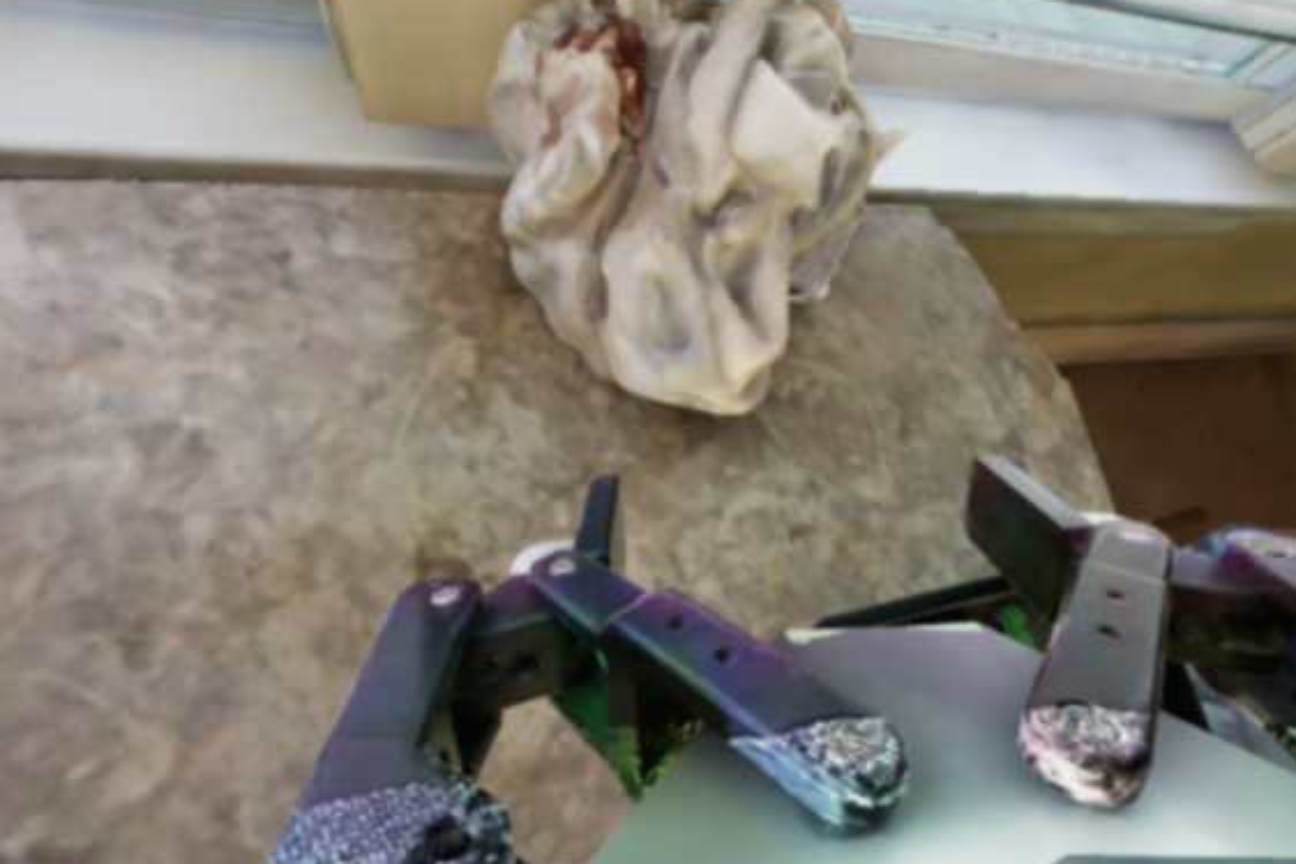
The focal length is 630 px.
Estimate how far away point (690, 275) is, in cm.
23.1
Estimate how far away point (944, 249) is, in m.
0.378
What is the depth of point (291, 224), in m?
0.269
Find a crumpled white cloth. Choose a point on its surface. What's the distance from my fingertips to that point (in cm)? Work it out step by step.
Where the fingertips would meet: pixel (785, 477), depth ~ 16.7 cm
Crumpled white cloth: pixel (695, 196), depth ~ 23.5 cm
Forward = object depth - fingertip depth = 23.5 - 16.7 = 6.8 cm
Right of the fingertips ~ -2.2 cm
Down from the fingertips ~ -9.7 cm
Total distance = sqrt(forward**2 + right**2 + down**2) = sqrt(6.8**2 + (-2.2)**2 + (-9.7)**2) = 12.0 cm
